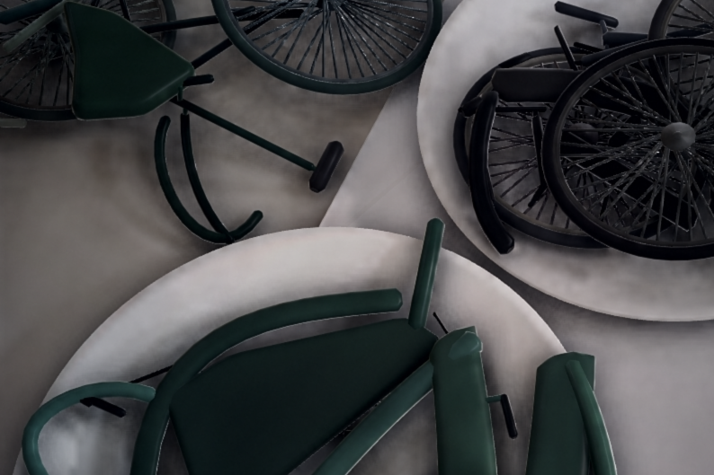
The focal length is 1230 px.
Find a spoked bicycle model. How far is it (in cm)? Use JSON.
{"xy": [324, 1], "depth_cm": 34.4}
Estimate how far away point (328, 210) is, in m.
0.328
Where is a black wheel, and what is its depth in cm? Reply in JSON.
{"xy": [678, 146], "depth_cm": 29.4}
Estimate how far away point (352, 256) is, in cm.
30.4
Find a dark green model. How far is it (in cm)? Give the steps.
Position in the image: (299, 397)
Edges: (224, 324), (293, 470)
Size in the image = √((293 − 224)² + (470 − 324)²) = 161 px
True size ≈ 3.8 cm
Depth = focal length × true size ÷ size in the image = 1230 × 3.8 ÷ 161 = 29.0 cm
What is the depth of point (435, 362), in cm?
28.1
